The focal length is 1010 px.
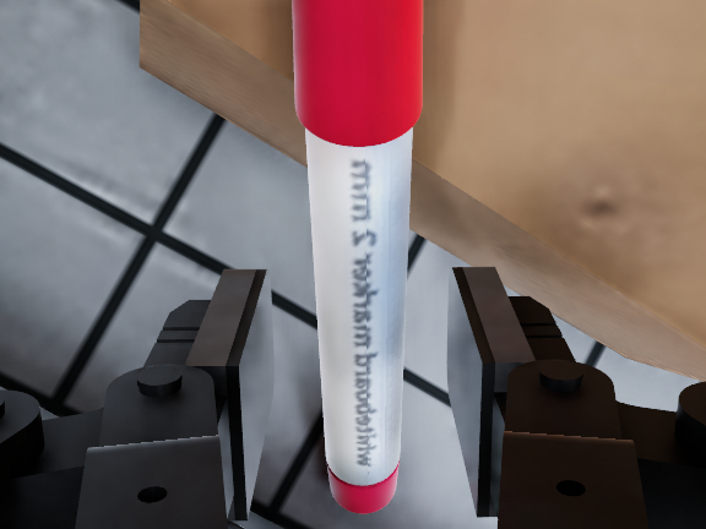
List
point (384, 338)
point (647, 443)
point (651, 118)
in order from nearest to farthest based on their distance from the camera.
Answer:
point (647, 443)
point (651, 118)
point (384, 338)

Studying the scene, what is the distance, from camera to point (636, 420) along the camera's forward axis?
0.12m

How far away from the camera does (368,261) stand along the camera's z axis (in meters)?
0.14

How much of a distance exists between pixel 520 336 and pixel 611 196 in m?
0.03

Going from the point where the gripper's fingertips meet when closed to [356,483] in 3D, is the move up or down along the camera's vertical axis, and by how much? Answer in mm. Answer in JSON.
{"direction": "down", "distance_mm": 29}

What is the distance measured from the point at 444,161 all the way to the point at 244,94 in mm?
41

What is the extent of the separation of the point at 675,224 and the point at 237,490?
0.07m

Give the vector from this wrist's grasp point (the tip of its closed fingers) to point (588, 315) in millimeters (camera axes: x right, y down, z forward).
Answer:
(43, -2, 36)

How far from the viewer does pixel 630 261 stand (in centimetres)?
15.0

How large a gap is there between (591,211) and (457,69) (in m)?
0.03

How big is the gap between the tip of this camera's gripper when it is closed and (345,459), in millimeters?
37

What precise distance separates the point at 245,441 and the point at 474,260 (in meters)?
0.09

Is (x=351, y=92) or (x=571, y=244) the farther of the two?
(x=571, y=244)

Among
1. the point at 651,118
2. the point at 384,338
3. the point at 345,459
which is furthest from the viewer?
the point at 345,459

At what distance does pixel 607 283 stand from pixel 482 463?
0.135 ft

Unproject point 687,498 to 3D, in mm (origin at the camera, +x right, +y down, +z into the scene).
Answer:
(36, 25, 109)

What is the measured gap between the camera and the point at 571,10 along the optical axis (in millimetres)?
127

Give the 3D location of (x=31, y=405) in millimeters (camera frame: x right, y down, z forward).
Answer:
(-35, 15, 112)

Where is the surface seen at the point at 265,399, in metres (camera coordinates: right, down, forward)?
(-0.013, 0.020, 0.151)

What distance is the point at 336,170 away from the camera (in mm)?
131

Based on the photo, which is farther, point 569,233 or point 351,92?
point 569,233

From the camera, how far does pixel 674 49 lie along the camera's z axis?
12.7 cm

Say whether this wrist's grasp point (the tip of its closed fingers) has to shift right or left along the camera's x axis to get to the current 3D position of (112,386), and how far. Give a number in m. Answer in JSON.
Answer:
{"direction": "left", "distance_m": 0.029}

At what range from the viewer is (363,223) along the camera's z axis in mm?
137

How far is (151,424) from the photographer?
10.8 centimetres

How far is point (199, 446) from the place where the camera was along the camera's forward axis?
0.09 meters

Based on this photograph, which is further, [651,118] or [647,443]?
[651,118]
